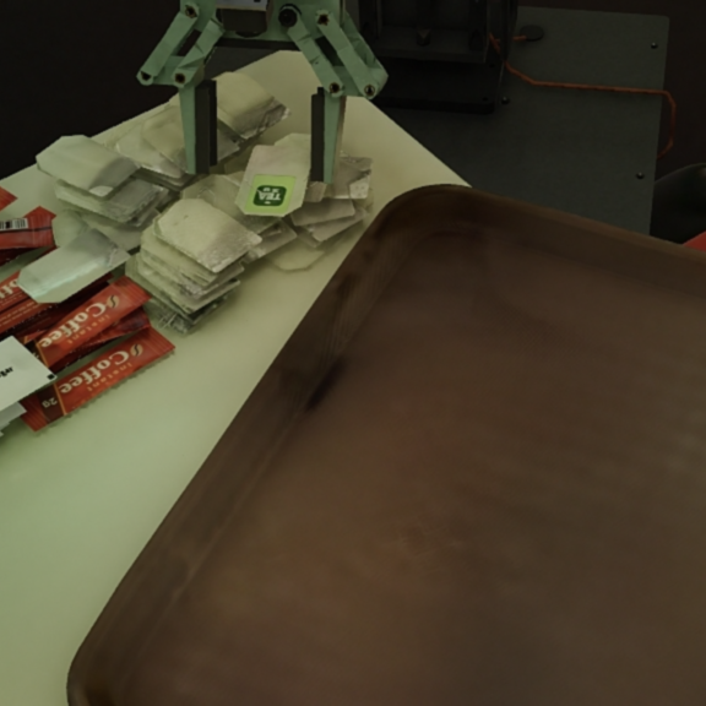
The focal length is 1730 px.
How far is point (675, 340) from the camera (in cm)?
96.8
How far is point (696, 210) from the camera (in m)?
2.123
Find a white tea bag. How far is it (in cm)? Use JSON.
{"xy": [281, 186], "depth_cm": 101.5}
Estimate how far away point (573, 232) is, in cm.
101.1
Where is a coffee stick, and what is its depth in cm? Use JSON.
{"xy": [145, 352], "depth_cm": 97.6}
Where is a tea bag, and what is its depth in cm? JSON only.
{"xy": [59, 283], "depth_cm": 98.3}
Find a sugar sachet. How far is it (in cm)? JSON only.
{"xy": [3, 373], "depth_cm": 92.7}
